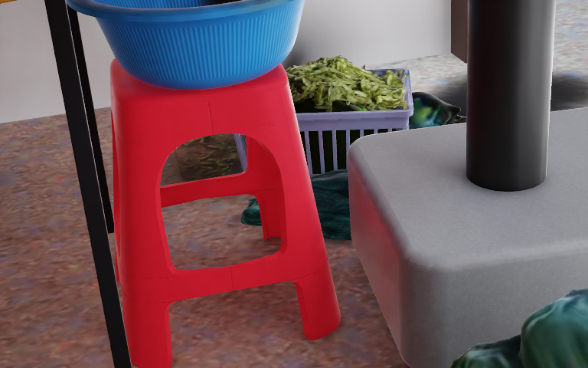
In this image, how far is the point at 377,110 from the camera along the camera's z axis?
6.849 ft

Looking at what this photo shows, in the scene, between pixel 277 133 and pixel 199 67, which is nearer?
pixel 199 67

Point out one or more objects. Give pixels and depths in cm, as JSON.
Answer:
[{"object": "stool", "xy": [266, 127], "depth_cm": 148.4}]

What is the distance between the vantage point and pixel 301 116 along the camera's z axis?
81.03 inches

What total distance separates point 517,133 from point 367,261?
35.8 centimetres

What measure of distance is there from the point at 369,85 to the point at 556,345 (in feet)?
3.703

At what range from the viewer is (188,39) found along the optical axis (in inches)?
53.92

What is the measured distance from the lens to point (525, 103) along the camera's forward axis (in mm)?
1443

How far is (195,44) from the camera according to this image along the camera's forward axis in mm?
1376

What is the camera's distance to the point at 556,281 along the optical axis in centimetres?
137.9

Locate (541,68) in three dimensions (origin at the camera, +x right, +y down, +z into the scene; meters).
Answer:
(0.373, -0.174, 1.429)

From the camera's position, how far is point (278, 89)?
1.478 meters

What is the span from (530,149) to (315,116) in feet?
2.188

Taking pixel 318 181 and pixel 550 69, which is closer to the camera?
pixel 550 69

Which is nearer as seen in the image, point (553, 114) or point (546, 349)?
point (546, 349)

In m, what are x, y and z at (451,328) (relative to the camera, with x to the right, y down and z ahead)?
(0.230, 0.211, 1.386)

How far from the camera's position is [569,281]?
4.536 ft

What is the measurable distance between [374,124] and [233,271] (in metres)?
0.649
